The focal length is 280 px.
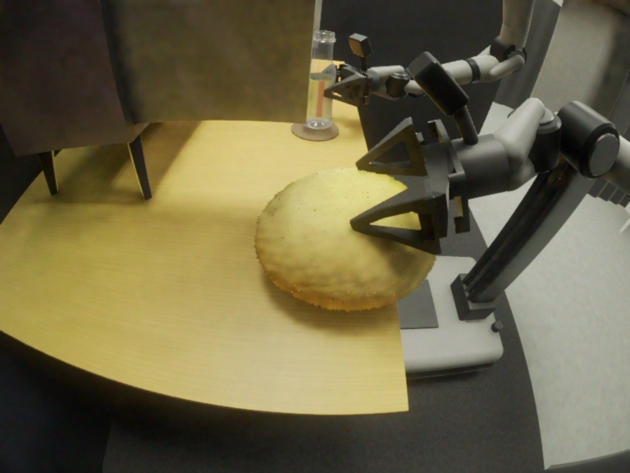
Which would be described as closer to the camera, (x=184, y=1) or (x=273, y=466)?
(x=184, y=1)

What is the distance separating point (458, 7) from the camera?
101.6 centimetres

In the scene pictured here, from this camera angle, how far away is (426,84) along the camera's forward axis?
6.57 inches

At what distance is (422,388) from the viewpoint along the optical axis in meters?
0.912

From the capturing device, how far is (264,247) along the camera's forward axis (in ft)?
0.889

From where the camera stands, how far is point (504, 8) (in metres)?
0.399

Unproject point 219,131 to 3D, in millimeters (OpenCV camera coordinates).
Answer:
(-208, -228, 566)

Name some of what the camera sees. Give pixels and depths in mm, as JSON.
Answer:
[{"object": "yellow rounded cushion", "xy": [334, 257], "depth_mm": 245}]

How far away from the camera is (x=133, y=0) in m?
0.193

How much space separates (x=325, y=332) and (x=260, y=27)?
336mm

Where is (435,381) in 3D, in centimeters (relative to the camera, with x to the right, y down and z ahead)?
(46.4, 55.9, 93.0)

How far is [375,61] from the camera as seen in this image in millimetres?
1319

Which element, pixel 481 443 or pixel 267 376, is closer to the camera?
pixel 267 376

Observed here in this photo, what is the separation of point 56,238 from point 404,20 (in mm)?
1644

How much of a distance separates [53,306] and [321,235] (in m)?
0.384

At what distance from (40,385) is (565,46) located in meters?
1.418

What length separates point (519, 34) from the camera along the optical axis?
41.9 cm

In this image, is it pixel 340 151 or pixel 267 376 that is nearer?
pixel 267 376
